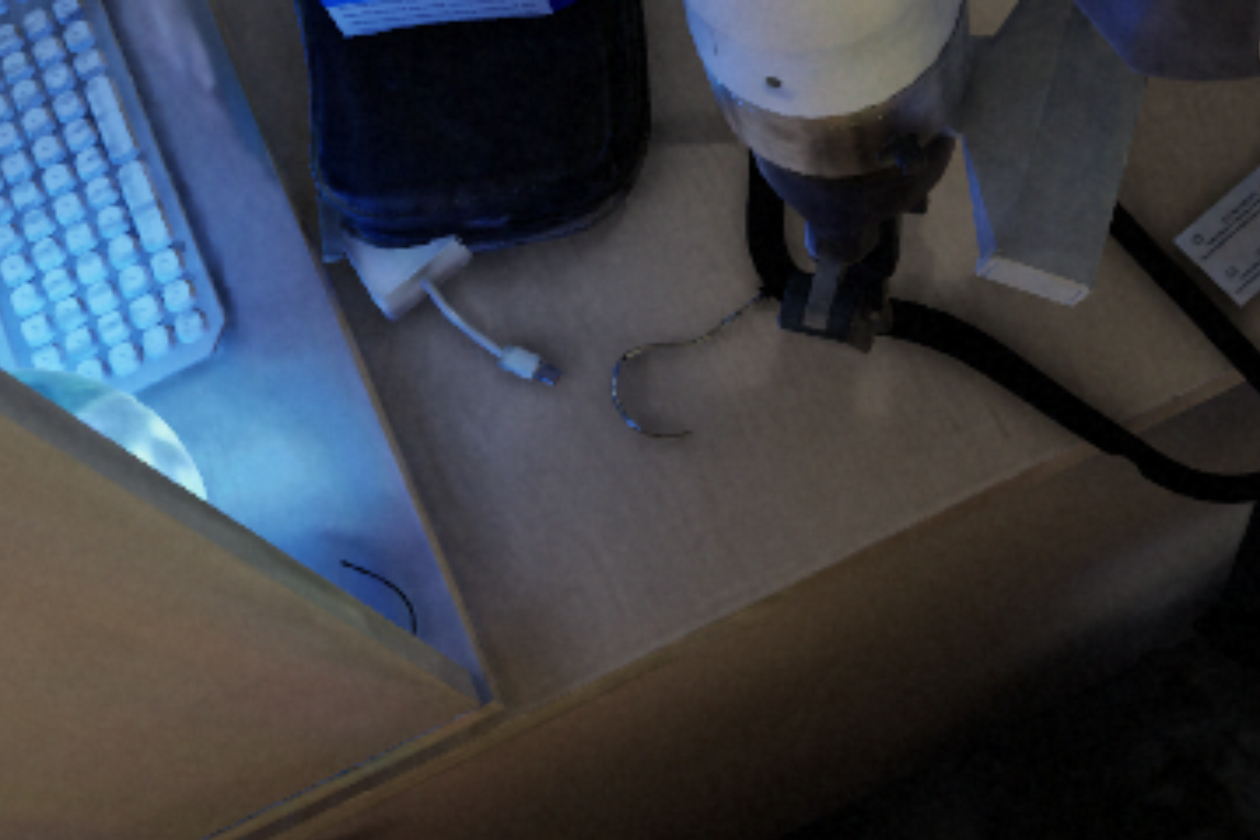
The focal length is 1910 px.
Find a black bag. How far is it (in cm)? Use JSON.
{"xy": [516, 148], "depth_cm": 85.1}
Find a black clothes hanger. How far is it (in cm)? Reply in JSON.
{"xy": [1037, 383], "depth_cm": 83.3}
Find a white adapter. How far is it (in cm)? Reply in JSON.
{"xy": [411, 271], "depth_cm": 87.3}
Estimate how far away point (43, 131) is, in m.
0.926
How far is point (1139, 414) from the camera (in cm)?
82.9
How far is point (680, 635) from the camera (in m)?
0.834
